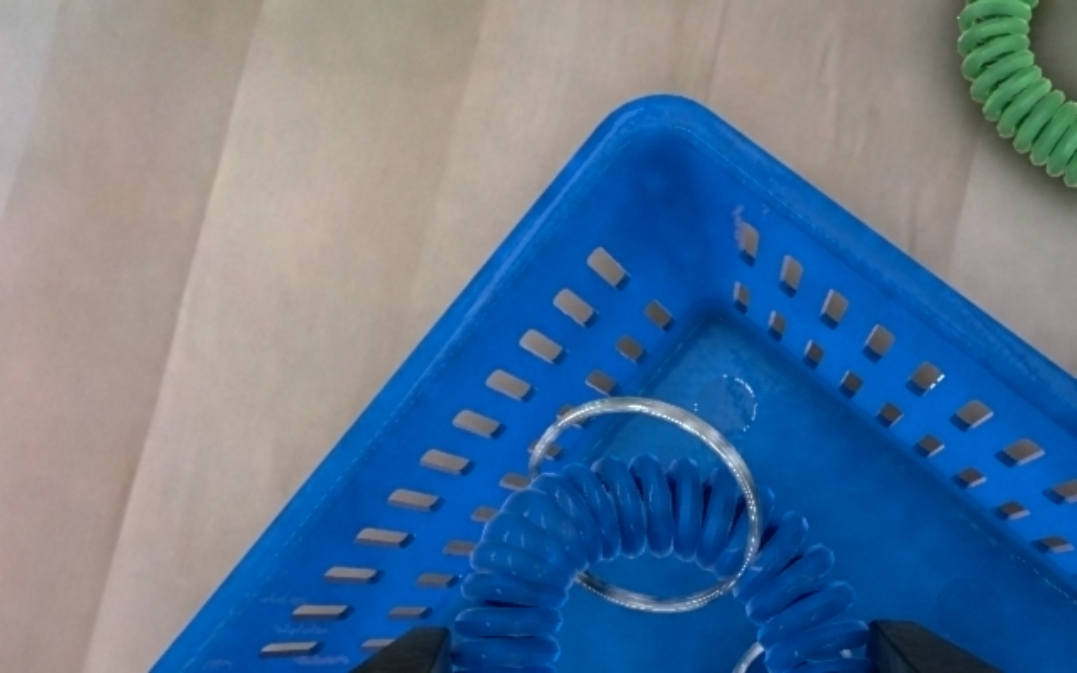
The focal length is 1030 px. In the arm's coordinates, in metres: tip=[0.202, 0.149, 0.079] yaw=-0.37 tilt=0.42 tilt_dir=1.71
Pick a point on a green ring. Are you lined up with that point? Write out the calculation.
Green ring: at (1045, 132)
Where the gripper would land: (718, 598)
Offset right in the image ≈ 0.053 m
Offset up in the image ≈ 0.073 m
Image right, in the arm's axes = (cos(yaw), sin(yaw)) = (cos(-0.37), sin(-0.37)) = (0.932, -0.362)
Image up, in the arm's axes = (-sin(yaw), cos(yaw)) = (0.362, 0.932)
Move = offset right × image right + offset up × image up = 0.053 × (0.932, -0.362) + 0.073 × (0.362, 0.932) = (0.076, 0.049) m
New position = tip + move = (0.202, 0.149) + (0.076, 0.049) = (0.278, 0.198) m
Length of the move = √(0.076² + 0.049²) = 0.090 m
Lined up (within 0.02 m)? 0.090 ≥ 0.02, so no
